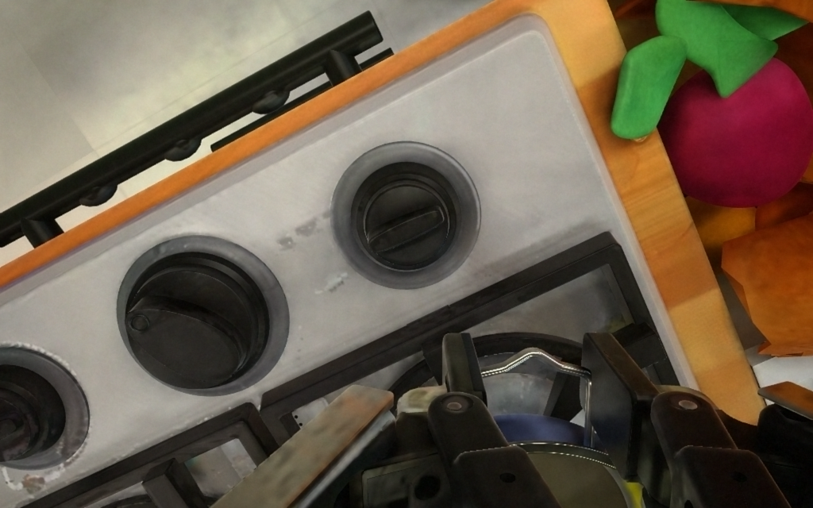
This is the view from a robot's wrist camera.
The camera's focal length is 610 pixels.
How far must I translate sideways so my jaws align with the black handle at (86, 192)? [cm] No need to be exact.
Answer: 18 to the left
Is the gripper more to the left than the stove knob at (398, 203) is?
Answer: no
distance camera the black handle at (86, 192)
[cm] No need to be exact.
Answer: 28
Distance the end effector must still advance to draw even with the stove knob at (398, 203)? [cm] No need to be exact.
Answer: 3
